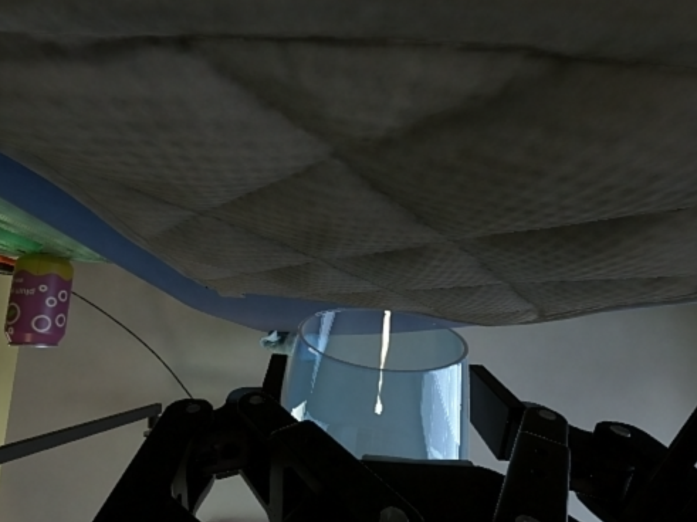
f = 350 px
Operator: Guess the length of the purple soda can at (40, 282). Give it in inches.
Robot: It's 4.6 inches long.
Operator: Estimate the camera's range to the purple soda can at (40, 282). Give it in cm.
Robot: About 43.5 centimetres from the camera.
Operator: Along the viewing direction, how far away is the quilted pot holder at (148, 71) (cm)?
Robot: It's about 4.5 centimetres away.
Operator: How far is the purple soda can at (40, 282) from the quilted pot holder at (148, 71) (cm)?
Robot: Close to 50.1 centimetres.
